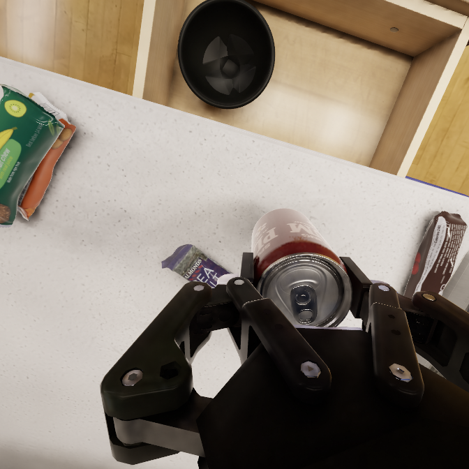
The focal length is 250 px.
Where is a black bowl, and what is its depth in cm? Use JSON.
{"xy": [220, 28], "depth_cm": 33.4}
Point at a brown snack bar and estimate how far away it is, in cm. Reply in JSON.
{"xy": [430, 263], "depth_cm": 27.4}
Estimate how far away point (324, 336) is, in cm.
9.1
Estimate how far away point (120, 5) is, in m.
0.920
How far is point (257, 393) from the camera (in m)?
0.068
